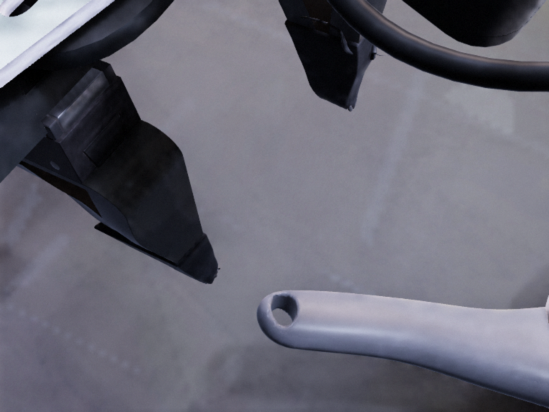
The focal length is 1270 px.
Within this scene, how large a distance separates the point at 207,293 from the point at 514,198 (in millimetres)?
125

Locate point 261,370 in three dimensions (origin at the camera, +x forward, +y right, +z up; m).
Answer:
(0.394, -0.004, -0.051)

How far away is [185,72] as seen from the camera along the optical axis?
0.50 metres

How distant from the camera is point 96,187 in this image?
0.850 ft

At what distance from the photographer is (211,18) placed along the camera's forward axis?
0.53m

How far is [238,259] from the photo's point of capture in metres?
0.43

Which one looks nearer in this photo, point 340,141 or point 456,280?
point 456,280

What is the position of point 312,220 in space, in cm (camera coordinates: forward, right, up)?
(44.5, 1.3, -0.5)

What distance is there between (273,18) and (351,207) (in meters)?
0.11

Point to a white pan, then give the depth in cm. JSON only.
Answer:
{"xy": [379, 327], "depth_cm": 36.2}

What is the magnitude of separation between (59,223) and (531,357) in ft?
0.53

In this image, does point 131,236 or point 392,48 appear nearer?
point 392,48

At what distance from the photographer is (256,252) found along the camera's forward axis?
431mm

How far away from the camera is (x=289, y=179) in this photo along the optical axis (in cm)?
45.9

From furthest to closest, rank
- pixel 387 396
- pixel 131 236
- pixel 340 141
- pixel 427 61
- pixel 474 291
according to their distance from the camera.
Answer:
pixel 340 141, pixel 474 291, pixel 387 396, pixel 131 236, pixel 427 61

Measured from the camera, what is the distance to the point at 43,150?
0.26 meters

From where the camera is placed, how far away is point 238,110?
484mm

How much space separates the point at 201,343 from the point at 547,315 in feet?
0.35
